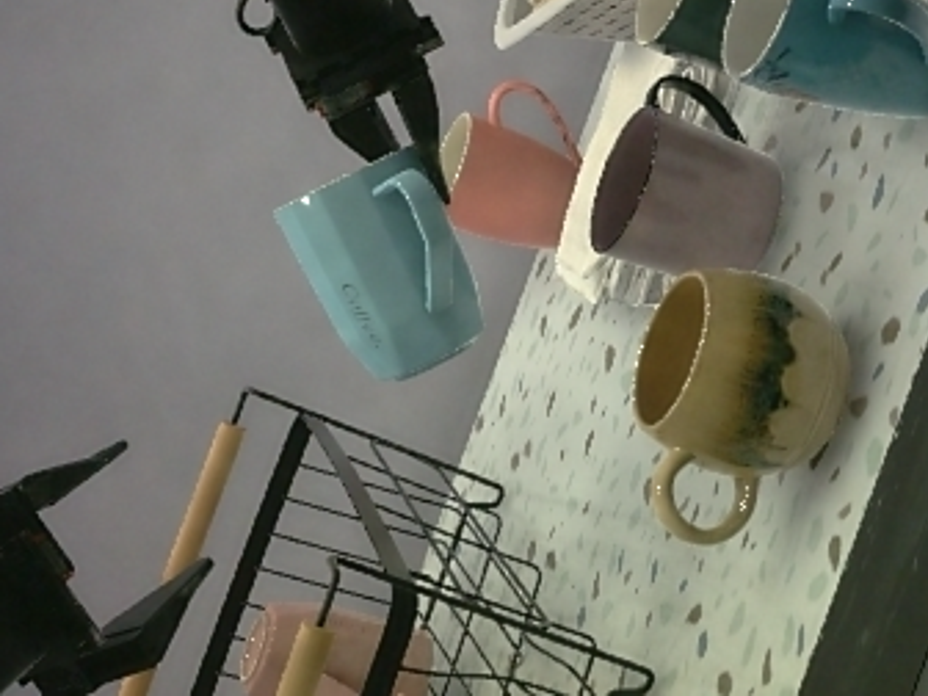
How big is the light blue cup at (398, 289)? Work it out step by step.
Actual span ≈ 11.2 cm
Edges: (342, 177), (437, 366)
Apparent span = √((437 − 342)² + (366 − 177)²) = 212 px
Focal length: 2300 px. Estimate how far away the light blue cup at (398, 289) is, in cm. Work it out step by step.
Depth = focal length × actual span ÷ apparent span = 2300 × 11.2 ÷ 212 = 121.5 cm
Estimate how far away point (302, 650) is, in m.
1.153
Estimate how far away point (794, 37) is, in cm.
111.5
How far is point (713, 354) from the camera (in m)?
1.106
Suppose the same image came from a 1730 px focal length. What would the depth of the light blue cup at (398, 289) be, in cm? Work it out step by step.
Depth = focal length × actual span ÷ apparent span = 1730 × 11.2 ÷ 212 = 91.4 cm
